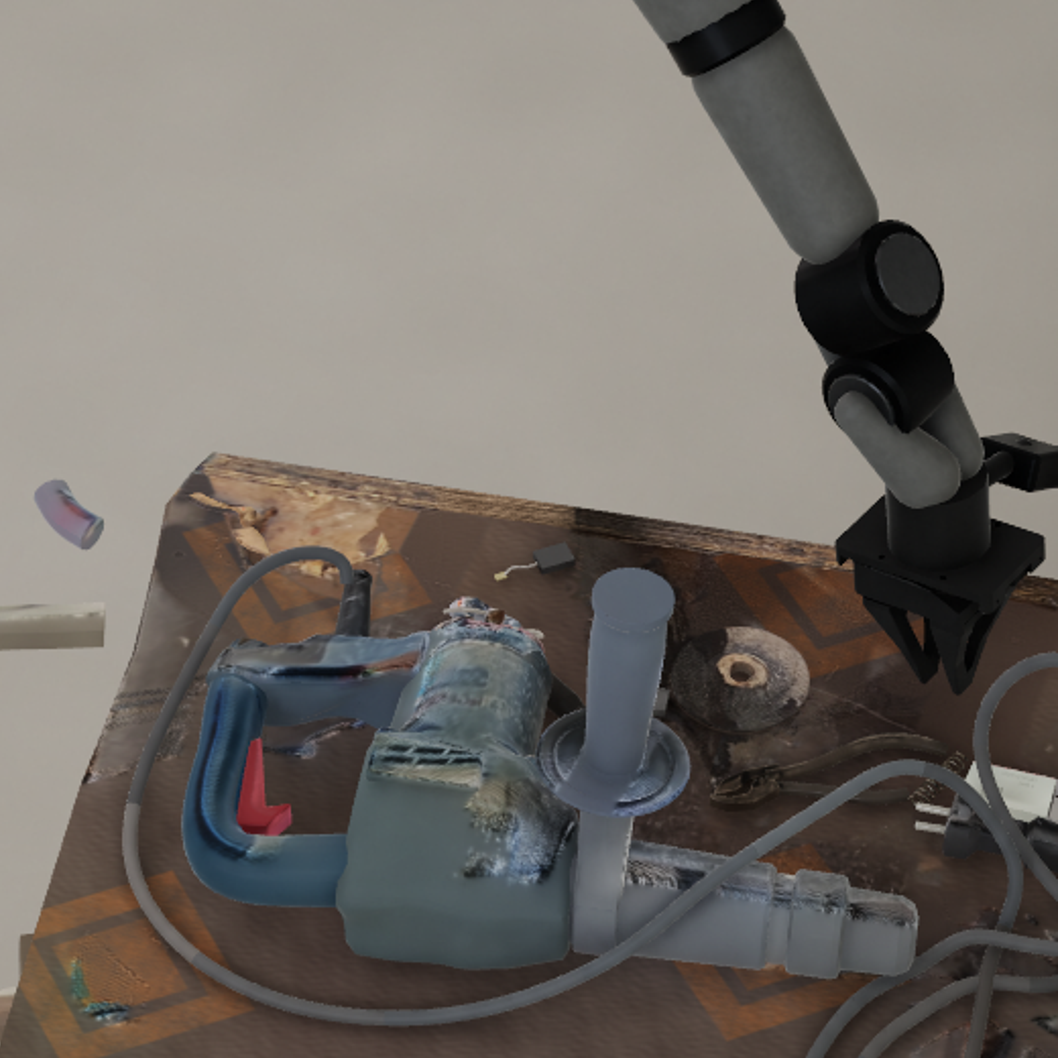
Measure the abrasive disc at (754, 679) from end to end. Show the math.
Real size ≈ 8.3 cm
Edge pixels: (671, 679), (809, 679)
Size in the image = 809 - 671 = 138 px
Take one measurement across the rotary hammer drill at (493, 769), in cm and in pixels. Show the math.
Real size ≈ 29.3 cm
Edge pixels: (191, 771), (689, 768)
Size in the image = sqrt((689 - 191)^2 + (771 - 768)^2) = 498 px
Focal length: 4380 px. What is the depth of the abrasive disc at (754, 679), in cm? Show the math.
Depth = focal length * real size / size in the image = 4380 * 8.3 / 138 = 263.4 cm
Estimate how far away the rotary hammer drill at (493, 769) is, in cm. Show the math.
Depth = focal length * real size / size in the image = 4380 * 29.3 / 498 = 257.7 cm
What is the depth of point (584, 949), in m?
2.463
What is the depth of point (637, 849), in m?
2.461
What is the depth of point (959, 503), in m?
2.407
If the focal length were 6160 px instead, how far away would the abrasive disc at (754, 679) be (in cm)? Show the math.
Depth = focal length * real size / size in the image = 6160 * 8.3 / 138 = 370.5 cm
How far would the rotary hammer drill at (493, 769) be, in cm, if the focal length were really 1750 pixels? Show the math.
Depth = focal length * real size / size in the image = 1750 * 29.3 / 498 = 103.0 cm
